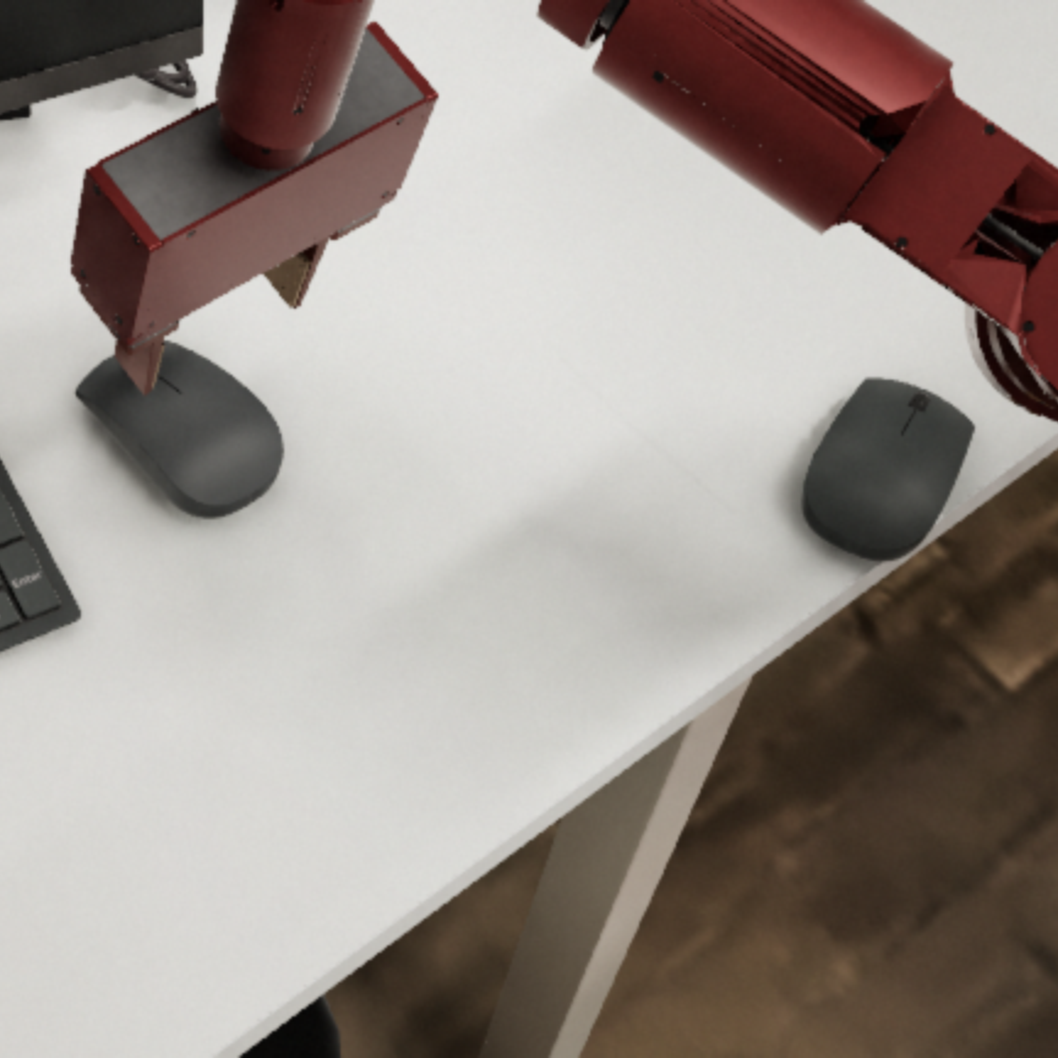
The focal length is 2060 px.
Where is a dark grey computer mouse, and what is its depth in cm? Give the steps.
Position in the image: (868, 476)
Edge pixels: (823, 439), (947, 501)
Apparent span = √((947 − 823)² + (501 − 439)²) = 139 px
Physical span ≈ 6.2 cm
Depth = focal length × physical span ÷ apparent span = 2060 × 6.2 ÷ 139 = 91.9 cm
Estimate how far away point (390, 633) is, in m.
0.914
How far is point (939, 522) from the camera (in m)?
0.965
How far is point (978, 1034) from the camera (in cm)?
162.6
